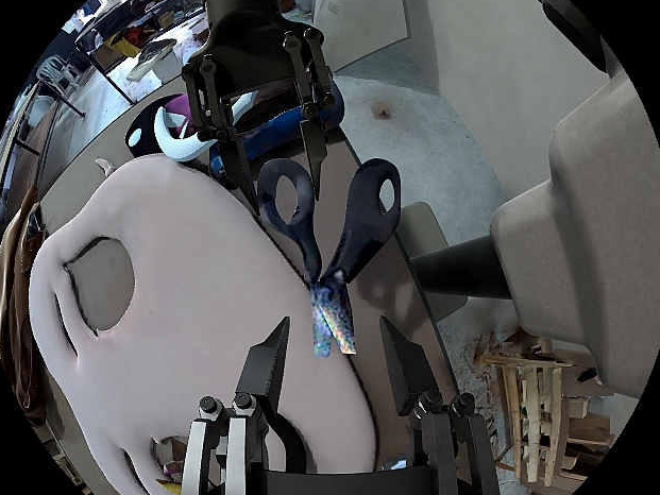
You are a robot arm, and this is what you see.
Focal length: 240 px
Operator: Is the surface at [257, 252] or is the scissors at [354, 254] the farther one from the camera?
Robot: Probably the surface at [257, 252].
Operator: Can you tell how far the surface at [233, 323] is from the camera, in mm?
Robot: That's 268 millimeters.
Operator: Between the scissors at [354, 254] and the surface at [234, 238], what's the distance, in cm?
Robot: Approximately 18.0 centimeters.
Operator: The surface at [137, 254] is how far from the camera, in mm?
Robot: Looks like 277 millimeters.
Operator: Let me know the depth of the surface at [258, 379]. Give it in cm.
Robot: Roughly 8.1 centimeters.
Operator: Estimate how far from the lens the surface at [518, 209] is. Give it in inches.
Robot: Maybe 8.9 inches.
